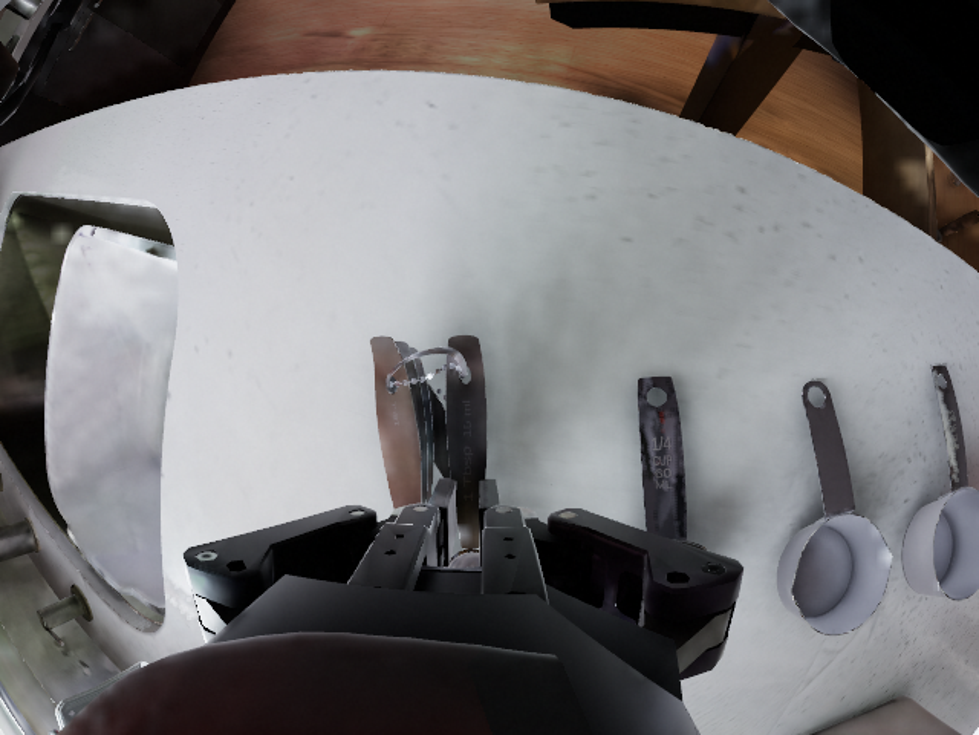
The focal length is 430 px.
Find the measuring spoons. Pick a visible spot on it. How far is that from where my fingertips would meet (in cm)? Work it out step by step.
Where the fingertips would meet: pixel (469, 502), depth ≈ 16.8 cm
Measuring spoons: pixel (436, 440), depth ≈ 17.3 cm
Forward = object depth - fingertip depth = 17.3 - 16.8 = 0.5 cm
Right of the fingertips ≈ -1.3 cm
Down from the fingertips ≈ -2.5 cm
Distance = √(forward² + right² + down²) = √(0.5² + (-1.3)² + (-2.5)²) = 2.9 cm
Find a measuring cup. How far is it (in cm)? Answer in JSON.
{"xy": [846, 581], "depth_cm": 14.4}
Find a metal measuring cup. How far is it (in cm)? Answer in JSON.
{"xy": [927, 568], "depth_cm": 11.4}
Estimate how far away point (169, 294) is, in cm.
47.8
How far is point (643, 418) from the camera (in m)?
0.170
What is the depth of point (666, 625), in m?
0.071
